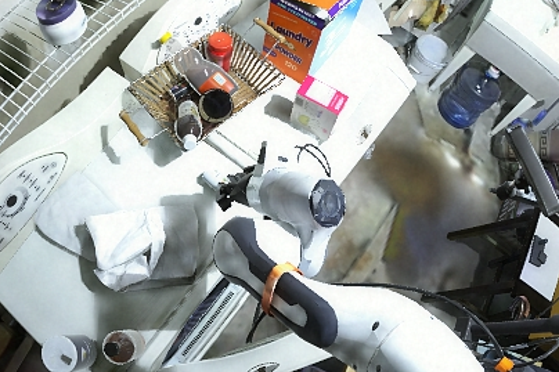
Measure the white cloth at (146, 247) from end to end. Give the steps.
True size ≈ 23.7 cm
Edges: (95, 254), (197, 242)
Size in pixels = sqrt((197 - 95)^2 + (254 - 242)^2) = 103 px
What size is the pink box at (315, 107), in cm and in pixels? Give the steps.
True size ≈ 12.2 cm
Edges: (294, 96), (338, 119)
Size in pixels = sqrt((338 - 294)^2 + (119 - 96)^2) = 50 px
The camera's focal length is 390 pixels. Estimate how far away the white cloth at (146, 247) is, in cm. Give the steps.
Distance = focal length * true size / size in pixels = 390 * 23.7 / 103 = 89.7 cm
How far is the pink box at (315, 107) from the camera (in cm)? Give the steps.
Distance = focal length * true size / size in pixels = 390 * 12.2 / 50 = 95.2 cm
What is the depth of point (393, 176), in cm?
202.5
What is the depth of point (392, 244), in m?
1.931
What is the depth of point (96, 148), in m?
0.955
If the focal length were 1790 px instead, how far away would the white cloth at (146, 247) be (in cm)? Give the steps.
Distance = focal length * true size / size in pixels = 1790 * 23.7 / 103 = 411.9 cm
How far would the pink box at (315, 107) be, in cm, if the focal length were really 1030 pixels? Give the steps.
Distance = focal length * true size / size in pixels = 1030 * 12.2 / 50 = 251.3 cm
